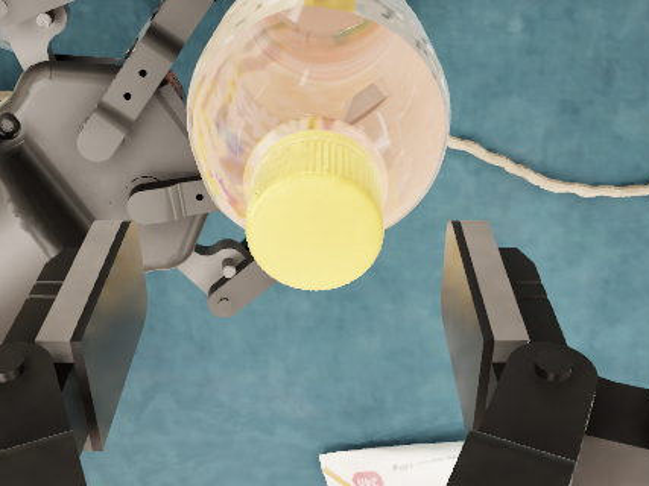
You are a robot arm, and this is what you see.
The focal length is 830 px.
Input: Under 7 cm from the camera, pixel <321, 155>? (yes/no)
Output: No
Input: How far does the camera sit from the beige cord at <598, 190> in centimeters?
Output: 40.7 cm
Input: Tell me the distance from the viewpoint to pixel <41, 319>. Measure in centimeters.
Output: 13.0 cm
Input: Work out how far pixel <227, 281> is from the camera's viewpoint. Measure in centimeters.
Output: 30.1 cm
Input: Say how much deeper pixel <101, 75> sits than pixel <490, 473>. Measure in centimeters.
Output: 17.7 cm
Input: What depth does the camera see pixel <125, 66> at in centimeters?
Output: 26.0 cm
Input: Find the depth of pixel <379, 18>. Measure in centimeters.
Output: 19.4 cm
